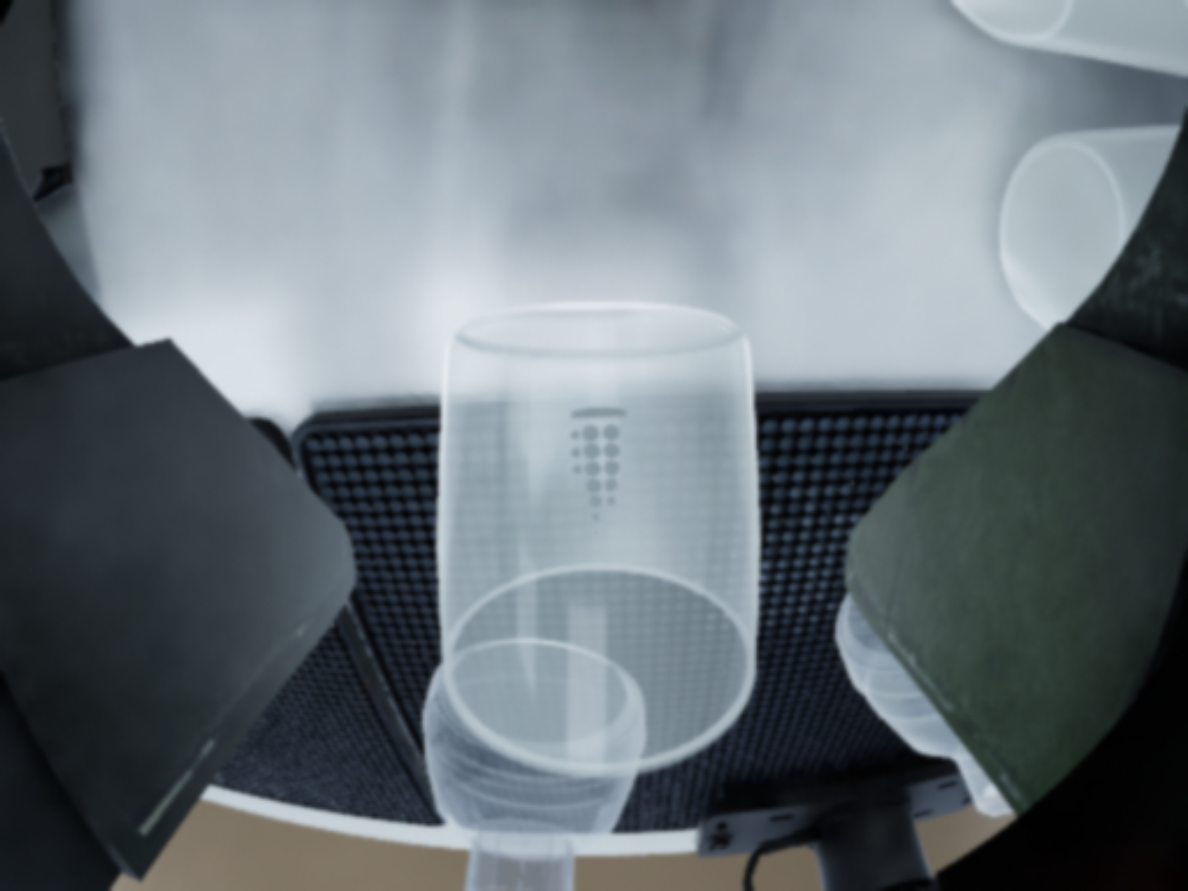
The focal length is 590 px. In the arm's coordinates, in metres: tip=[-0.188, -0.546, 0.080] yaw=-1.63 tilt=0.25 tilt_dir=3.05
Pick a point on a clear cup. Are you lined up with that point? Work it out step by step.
Clear cup: at (662, 474)
Where the gripper would land: (595, 482)
Error right in the image ≈ 0.012 m
Error up in the image ≈ 0.001 m
Image right, in the arm's axes = (cos(yaw), sin(yaw)) = (cos(-1.63), sin(-1.63)) = (-0.059, -0.998)
Image up, in the arm's axes = (-sin(yaw), cos(yaw)) = (0.998, -0.059)
Move = error right × image right + error up × image up = 0.012 × (-0.059, -0.998) + 0.001 × (0.998, -0.059) = (0.000, -0.012) m
Goal = tip + move = (-0.188, -0.546) + (0.000, -0.012) = (-0.188, -0.558) m
Length of the move = √(0.000² + (-0.012)²) = 0.012 m
Lined up (within 0.02 m)? 0.012 < 0.02, so yes
